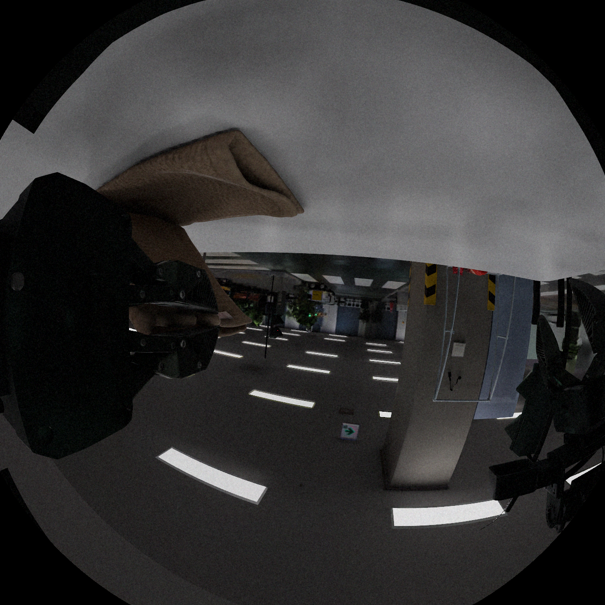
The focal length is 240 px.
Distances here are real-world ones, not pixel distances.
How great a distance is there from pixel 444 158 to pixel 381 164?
5.3cm

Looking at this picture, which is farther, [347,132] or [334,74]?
[347,132]

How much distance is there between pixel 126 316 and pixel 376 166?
7.80 inches

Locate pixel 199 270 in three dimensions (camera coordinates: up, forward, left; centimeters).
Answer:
(2.2, 15.0, 7.0)

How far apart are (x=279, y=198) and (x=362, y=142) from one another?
101 millimetres

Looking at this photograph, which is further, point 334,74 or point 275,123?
point 275,123

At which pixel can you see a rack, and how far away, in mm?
(434, 398), 1584 mm

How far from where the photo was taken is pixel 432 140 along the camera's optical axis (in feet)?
0.389

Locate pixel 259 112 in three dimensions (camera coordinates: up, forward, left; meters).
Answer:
(0.123, 0.118, 0.028)

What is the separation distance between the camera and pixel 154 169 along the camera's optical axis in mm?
152

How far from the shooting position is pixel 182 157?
137 millimetres

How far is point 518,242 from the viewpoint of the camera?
9.12 inches

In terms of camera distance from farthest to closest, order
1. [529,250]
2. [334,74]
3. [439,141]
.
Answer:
[529,250] > [439,141] > [334,74]

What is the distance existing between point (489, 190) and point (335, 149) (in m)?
0.145

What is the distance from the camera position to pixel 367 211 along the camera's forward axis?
0.262 m

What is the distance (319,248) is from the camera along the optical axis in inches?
18.26

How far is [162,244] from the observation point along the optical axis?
9.76 inches

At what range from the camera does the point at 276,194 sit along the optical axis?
205 millimetres
